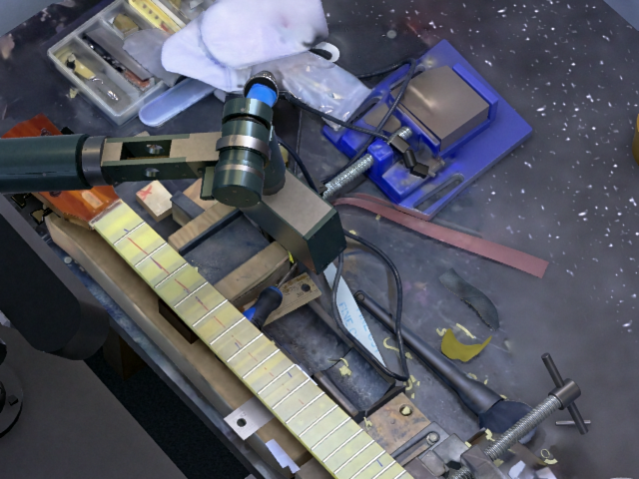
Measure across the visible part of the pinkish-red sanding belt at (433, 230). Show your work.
Physical size ≈ 23.2 cm
Edge pixels: (339, 198), (546, 270)
Apparent size = sqrt((546 - 339)^2 + (270 - 198)^2) = 219 px
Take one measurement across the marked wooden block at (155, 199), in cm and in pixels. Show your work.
Physical size ≈ 4.0 cm
Edge pixels: (144, 187), (169, 214)
Apparent size = sqrt((169 - 144)^2 + (214 - 187)^2) = 37 px
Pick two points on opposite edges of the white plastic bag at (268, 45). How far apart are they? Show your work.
Physical size ≈ 19.5 cm
Edge pixels: (161, 45), (335, 45)
Apparent size = 335 - 161 = 174 px
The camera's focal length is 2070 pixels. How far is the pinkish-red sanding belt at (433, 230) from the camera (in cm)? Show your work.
Depth = focal length * physical size / apparent size = 2070 * 23.2 / 219 = 219.3 cm
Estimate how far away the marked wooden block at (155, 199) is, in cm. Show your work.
Depth = focal length * physical size / apparent size = 2070 * 4.0 / 37 = 223.8 cm
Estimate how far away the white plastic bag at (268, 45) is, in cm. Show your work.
Depth = focal length * physical size / apparent size = 2070 * 19.5 / 174 = 232.0 cm
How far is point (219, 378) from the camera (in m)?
2.057
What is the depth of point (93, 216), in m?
2.100
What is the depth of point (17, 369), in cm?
145.4
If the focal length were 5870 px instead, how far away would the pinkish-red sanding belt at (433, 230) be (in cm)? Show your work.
Depth = focal length * physical size / apparent size = 5870 * 23.2 / 219 = 621.8 cm
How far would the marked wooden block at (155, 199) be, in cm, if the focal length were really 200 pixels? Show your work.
Depth = focal length * physical size / apparent size = 200 * 4.0 / 37 = 21.6 cm
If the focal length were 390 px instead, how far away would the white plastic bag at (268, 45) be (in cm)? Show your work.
Depth = focal length * physical size / apparent size = 390 * 19.5 / 174 = 43.7 cm
